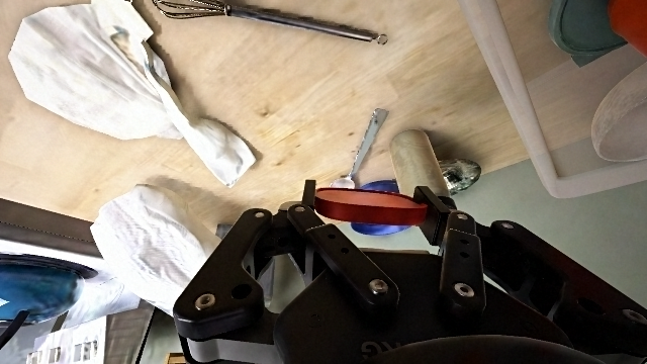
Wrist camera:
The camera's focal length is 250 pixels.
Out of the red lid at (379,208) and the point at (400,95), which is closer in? The red lid at (379,208), I think.
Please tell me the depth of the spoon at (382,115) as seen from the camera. About 10.6 inches from the camera.
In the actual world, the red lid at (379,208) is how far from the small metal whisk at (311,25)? About 5.9 inches apart.
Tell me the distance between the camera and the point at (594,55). About 8.4 inches.
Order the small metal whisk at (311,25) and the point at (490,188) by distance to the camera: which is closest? I'd say the small metal whisk at (311,25).
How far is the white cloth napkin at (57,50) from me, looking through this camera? Close to 7.8 inches.
